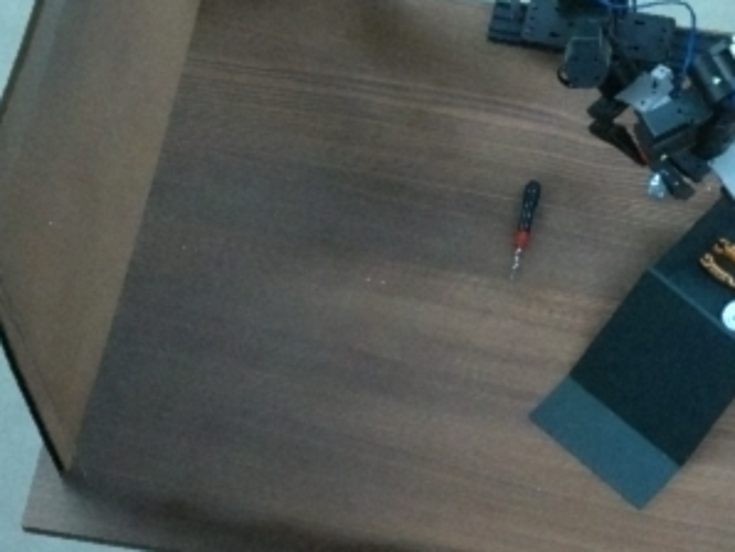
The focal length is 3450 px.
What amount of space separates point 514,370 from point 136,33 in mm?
658

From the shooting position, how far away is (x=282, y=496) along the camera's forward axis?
4.46 meters

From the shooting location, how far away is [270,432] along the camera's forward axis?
4.50 meters

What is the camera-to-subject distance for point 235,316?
458.2cm

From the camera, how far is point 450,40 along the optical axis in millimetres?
4730

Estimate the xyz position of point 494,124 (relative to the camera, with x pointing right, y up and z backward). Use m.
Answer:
(0.172, 0.206, -4.668)

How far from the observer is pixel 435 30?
186.59 inches

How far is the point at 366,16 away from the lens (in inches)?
187.40

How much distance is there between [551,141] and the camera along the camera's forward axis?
4.65 meters

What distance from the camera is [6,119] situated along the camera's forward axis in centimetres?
395.0

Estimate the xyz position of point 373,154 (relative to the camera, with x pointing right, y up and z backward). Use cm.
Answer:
(0.8, 16.5, -466.6)
